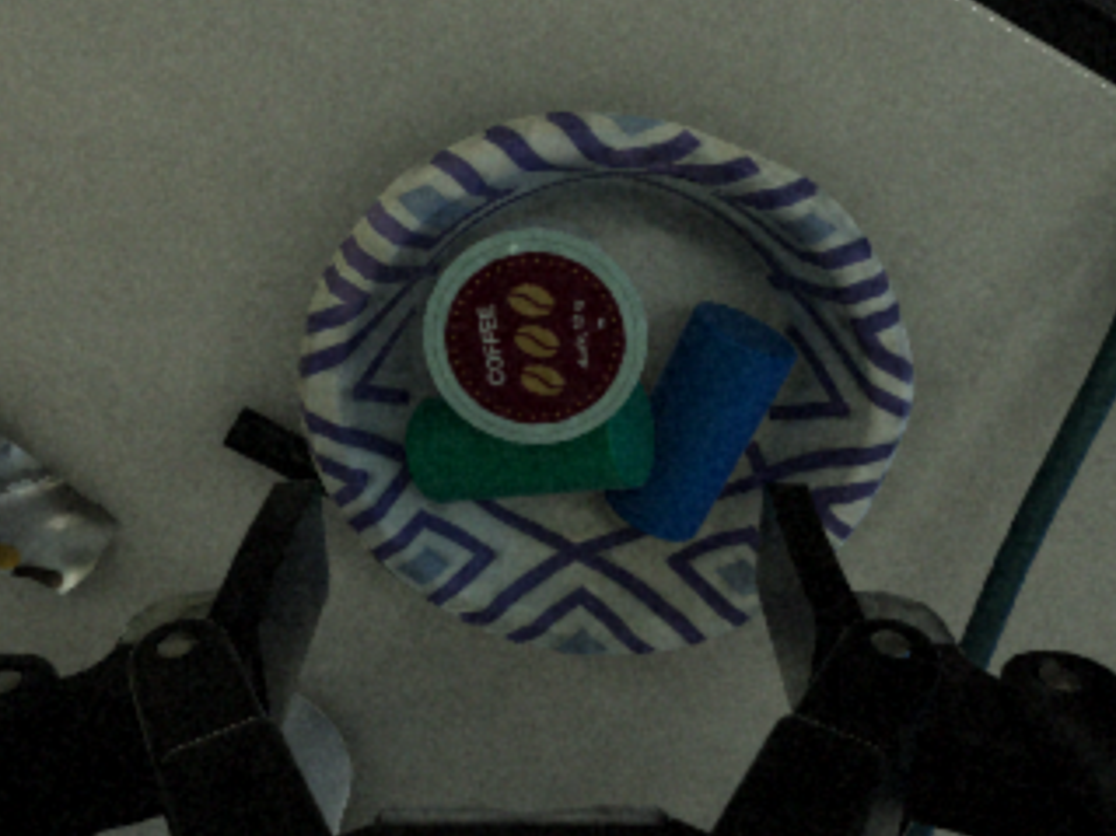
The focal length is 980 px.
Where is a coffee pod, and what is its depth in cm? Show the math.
Location: (526, 376)
Opposite edges: (458, 258), (611, 412)
Size in pixels = sqrt((611 - 458)^2 + (412 - 258)^2) = 217 px
Physical size ≈ 5.0 cm
Distance = focal length * physical size / size in pixels = 980 * 5.0 / 217 = 22.6 cm
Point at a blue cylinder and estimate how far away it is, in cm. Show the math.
Location: (729, 365)
Opposite edges: (643, 534), (751, 318)
Size in pixels = sqrt((751 - 643)^2 + (534 - 318)^2) = 241 px
Physical size ≈ 6.4 cm
Distance = focal length * physical size / size in pixels = 980 * 6.4 / 241 = 26.0 cm
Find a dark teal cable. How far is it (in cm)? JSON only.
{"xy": [998, 606], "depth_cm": 24.5}
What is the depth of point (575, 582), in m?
0.279
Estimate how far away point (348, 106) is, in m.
0.249
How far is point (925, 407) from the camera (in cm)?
28.4
